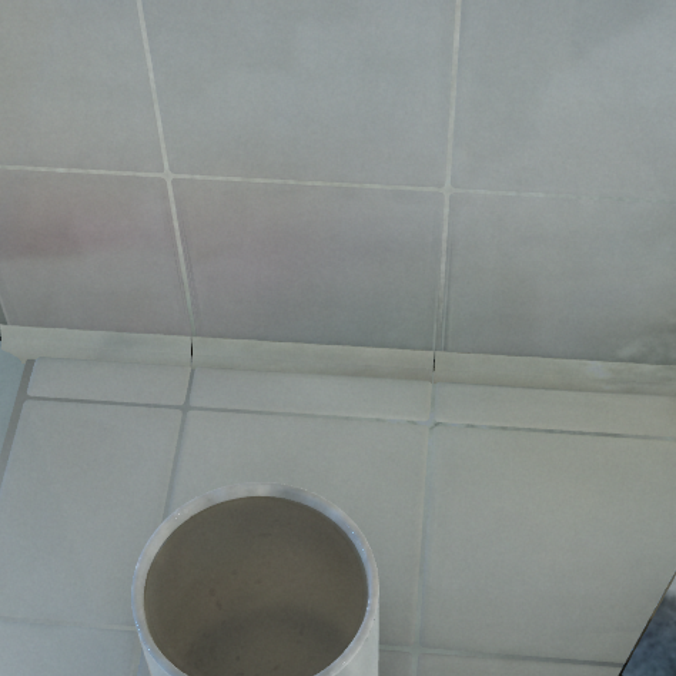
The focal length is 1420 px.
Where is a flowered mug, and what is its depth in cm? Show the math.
Location: (277, 608)
Endpoints: (148, 667), (377, 646)
Span in the image = √((377 − 148)² + (667 − 646)²) = 230 px
Real span ≈ 7.7 cm
Distance = focal length × real span ÷ span in the image = 1420 × 7.7 ÷ 230 = 47.5 cm
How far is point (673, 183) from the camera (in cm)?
54.5
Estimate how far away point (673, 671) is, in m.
0.422
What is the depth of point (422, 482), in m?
0.616
